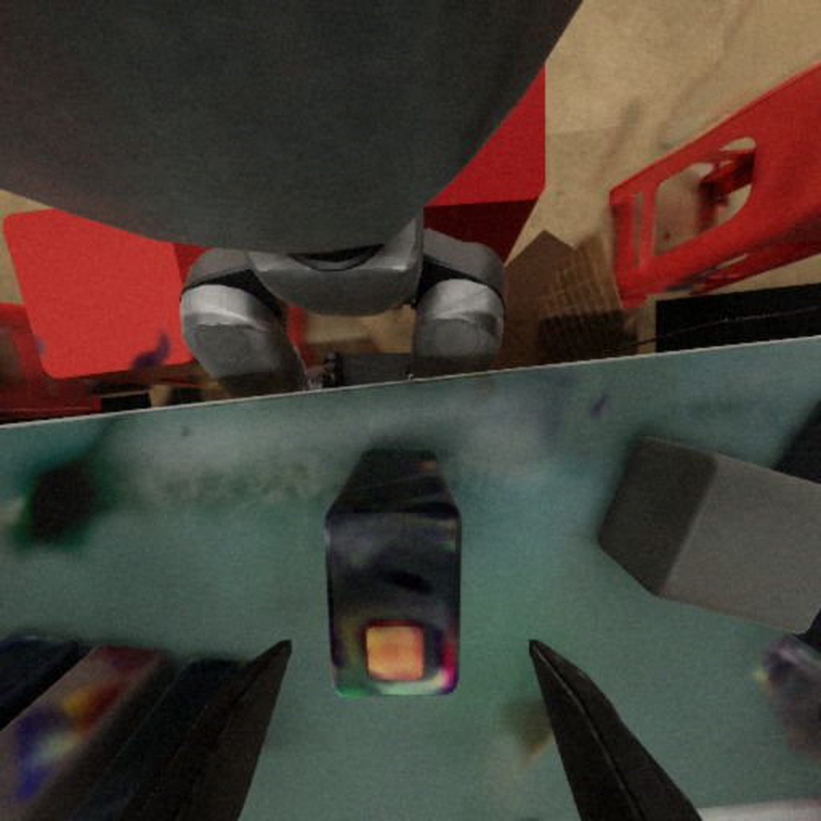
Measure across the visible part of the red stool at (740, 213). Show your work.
Physical size ≈ 37.8 cm
Endpoints: (694, 136), (774, 269)
Size in the image = √((774 - 694)² + (269 - 136)²) = 155 px
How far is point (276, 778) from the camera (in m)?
0.235
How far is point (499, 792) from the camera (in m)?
0.240
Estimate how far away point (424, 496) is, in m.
0.118
